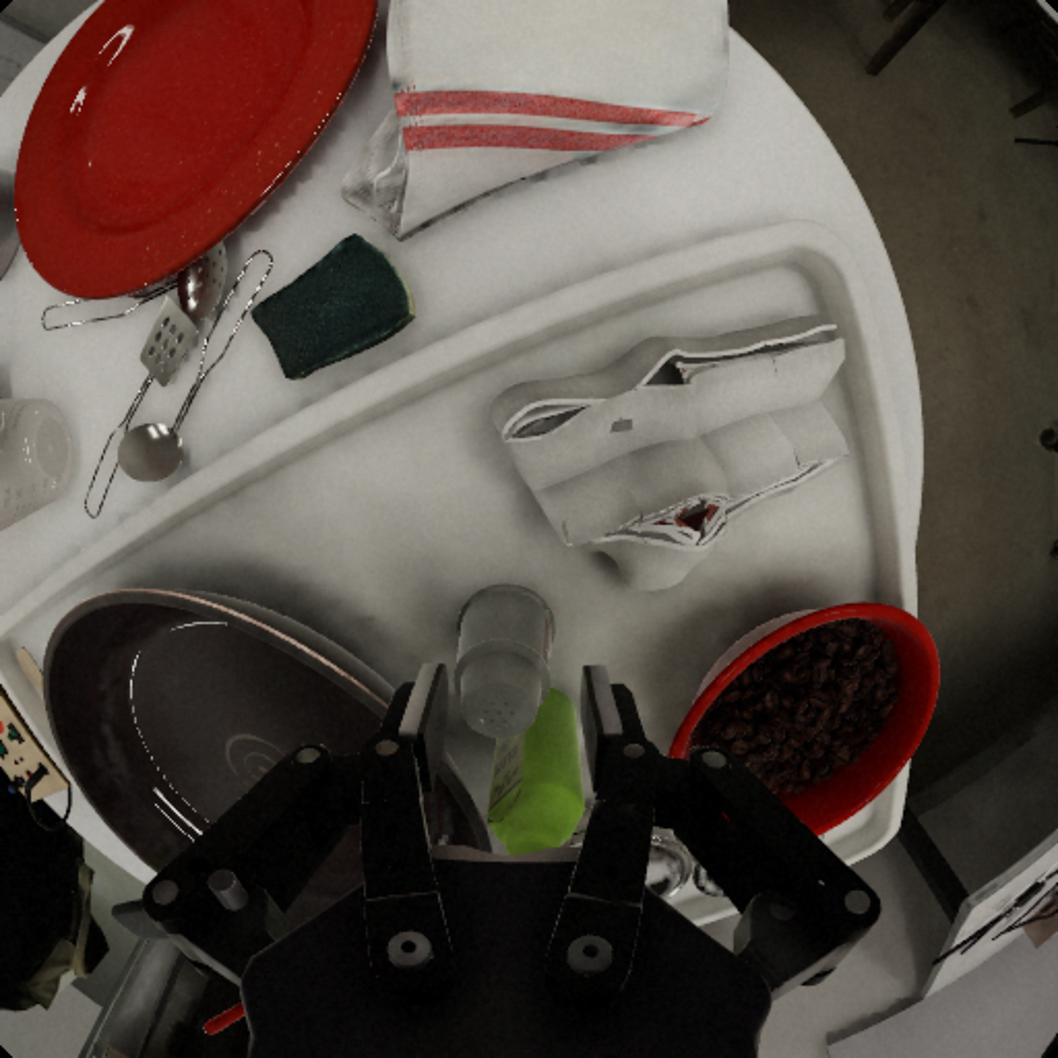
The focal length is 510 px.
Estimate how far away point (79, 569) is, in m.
0.215
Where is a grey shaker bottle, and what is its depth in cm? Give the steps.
Position in the image: (511, 639)
Opposite edges: (457, 657), (549, 664)
Size in pixels = √((549 − 457)² + (664 − 657)²) = 92 px
True size ≈ 3.7 cm
Distance = focal length × true size / size in pixels = 510 × 3.7 / 92 = 20.5 cm
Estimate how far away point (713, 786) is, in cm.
9.4
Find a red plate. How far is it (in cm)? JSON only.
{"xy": [158, 94], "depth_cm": 15.7}
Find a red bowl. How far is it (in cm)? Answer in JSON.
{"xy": [901, 734], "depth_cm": 22.2}
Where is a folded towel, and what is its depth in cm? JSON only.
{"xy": [606, 474], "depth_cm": 19.8}
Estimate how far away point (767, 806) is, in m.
0.086
